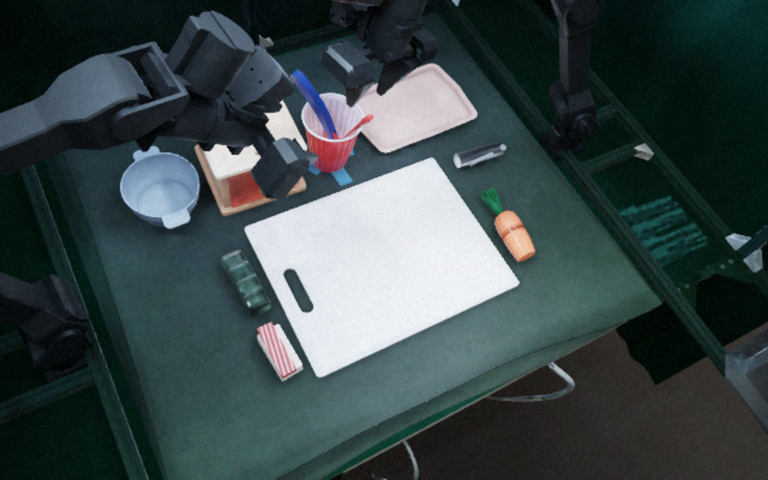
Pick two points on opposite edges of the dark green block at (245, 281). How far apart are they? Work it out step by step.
Physical span: about 10.5 cm
Edges: (229, 253), (263, 313)
Apparent span = sqrt((263 - 229)^2 + (313 - 253)^2) = 69 px
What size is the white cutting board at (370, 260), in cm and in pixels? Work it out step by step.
Physical span: about 36.3 cm
Edges: (280, 303), (472, 214)
Apparent span = sqrt((472 - 280)^2 + (303 - 214)^2) = 212 px
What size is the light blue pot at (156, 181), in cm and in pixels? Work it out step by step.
Physical span: about 12.1 cm
Edges: (124, 172), (196, 202)
Apparent span = sqrt((196 - 124)^2 + (202 - 172)^2) = 78 px
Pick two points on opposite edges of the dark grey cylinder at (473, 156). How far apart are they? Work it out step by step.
Physical span: about 10.0 cm
Edges: (453, 162), (506, 147)
Apparent span = sqrt((506 - 453)^2 + (162 - 147)^2) = 55 px
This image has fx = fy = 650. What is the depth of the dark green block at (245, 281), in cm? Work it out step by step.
Distance from the camera = focal length * physical span / apparent span = 650 * 10.5 / 69 = 98.9 cm
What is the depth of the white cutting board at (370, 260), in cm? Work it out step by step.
Distance from the camera = focal length * physical span / apparent span = 650 * 36.3 / 212 = 111.3 cm
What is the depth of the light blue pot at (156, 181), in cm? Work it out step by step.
Distance from the camera = focal length * physical span / apparent span = 650 * 12.1 / 78 = 100.8 cm
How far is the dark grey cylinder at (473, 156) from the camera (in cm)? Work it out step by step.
Distance from the camera = focal length * physical span / apparent span = 650 * 10.0 / 55 = 118.2 cm
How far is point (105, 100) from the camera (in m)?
0.569
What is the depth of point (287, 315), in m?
0.985
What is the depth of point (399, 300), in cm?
102.3
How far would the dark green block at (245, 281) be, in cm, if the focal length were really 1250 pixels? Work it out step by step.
Distance from the camera = focal length * physical span / apparent span = 1250 * 10.5 / 69 = 190.2 cm
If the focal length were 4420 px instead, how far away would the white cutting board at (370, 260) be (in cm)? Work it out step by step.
Distance from the camera = focal length * physical span / apparent span = 4420 * 36.3 / 212 = 756.8 cm
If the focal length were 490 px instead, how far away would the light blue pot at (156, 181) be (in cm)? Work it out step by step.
Distance from the camera = focal length * physical span / apparent span = 490 * 12.1 / 78 = 76.0 cm
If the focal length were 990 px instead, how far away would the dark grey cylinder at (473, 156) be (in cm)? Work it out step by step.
Distance from the camera = focal length * physical span / apparent span = 990 * 10.0 / 55 = 180.0 cm
